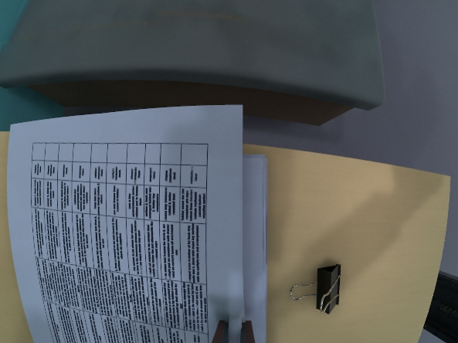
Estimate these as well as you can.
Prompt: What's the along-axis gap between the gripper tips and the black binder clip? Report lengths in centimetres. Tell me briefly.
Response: Estimated 3.3 centimetres.

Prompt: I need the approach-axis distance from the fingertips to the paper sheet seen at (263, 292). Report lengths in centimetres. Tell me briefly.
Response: 3.0 centimetres along the approach axis.

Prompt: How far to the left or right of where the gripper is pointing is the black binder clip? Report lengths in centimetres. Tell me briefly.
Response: 7.9 centimetres right or so.

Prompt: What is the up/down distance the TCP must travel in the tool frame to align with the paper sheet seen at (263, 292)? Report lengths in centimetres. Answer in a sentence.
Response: Moving 2.1 centimetres up aligns it.

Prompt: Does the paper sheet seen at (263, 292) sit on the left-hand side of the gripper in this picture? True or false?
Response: False

